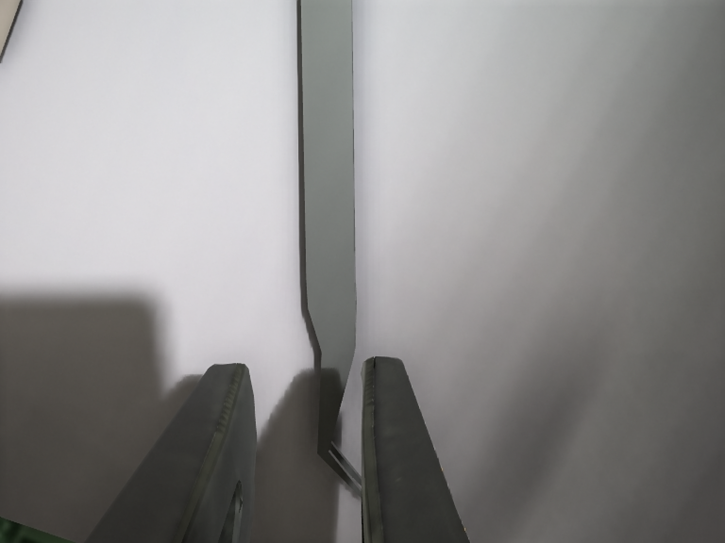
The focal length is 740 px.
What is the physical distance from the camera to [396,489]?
72mm

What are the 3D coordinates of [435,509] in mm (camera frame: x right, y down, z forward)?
(7, 22, 69)

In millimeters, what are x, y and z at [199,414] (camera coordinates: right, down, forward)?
(-18, 16, 84)

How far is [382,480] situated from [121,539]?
25mm

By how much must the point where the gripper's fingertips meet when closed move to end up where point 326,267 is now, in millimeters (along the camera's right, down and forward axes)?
(1, -16, 23)

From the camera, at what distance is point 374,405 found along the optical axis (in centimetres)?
8.5

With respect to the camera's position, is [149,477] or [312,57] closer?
[149,477]

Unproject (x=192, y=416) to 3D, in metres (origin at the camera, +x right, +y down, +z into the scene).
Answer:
(-0.019, 0.016, 0.084)

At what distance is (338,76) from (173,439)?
6.5 centimetres

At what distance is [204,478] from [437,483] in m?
0.023

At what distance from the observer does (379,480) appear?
0.239 feet

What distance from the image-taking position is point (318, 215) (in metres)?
0.122

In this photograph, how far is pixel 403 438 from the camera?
0.260 ft

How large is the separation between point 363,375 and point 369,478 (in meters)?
0.020

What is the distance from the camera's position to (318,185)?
0.398 ft

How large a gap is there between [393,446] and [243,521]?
0.026 meters

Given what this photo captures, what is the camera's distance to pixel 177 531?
66 millimetres

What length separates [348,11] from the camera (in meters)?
0.117

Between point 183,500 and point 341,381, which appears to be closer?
point 183,500

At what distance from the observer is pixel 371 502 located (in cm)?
7.0

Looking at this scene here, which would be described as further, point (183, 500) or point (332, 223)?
point (332, 223)

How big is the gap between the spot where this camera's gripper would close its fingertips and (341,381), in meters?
0.025

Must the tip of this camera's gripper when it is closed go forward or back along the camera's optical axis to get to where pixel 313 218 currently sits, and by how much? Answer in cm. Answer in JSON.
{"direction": "forward", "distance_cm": 2.2}
